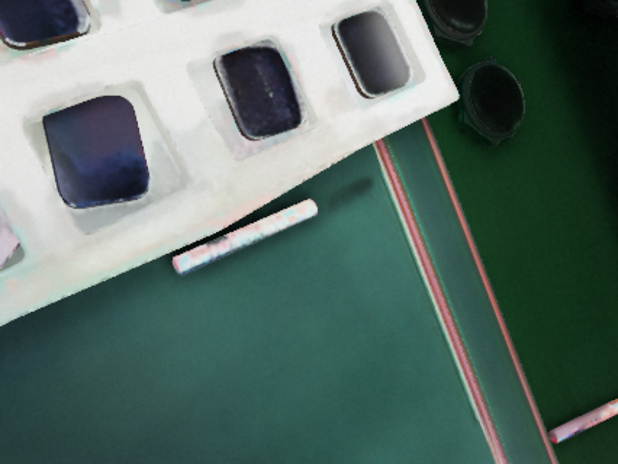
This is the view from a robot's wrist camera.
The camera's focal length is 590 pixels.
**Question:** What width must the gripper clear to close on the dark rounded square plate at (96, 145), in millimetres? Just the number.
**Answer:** 38

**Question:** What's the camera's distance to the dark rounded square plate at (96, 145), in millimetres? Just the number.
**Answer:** 256

